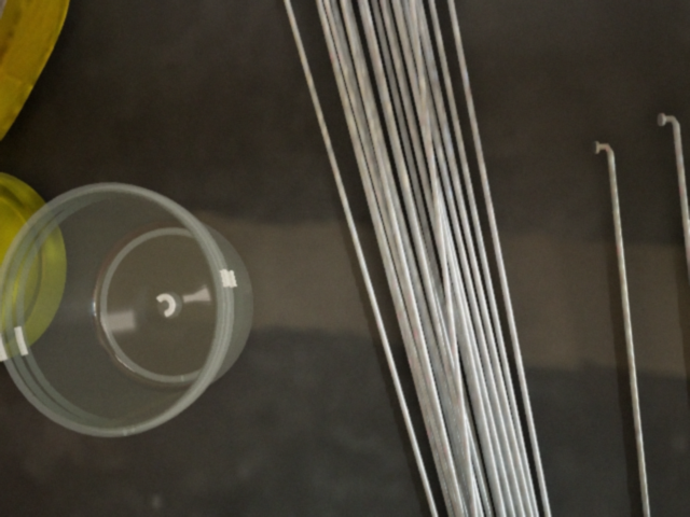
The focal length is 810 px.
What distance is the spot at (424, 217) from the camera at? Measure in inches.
10.8
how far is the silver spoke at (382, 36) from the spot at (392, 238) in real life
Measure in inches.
2.8
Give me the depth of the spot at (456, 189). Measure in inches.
10.6
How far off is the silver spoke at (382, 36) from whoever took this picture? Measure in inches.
10.9
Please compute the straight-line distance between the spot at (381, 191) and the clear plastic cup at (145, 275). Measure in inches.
3.6
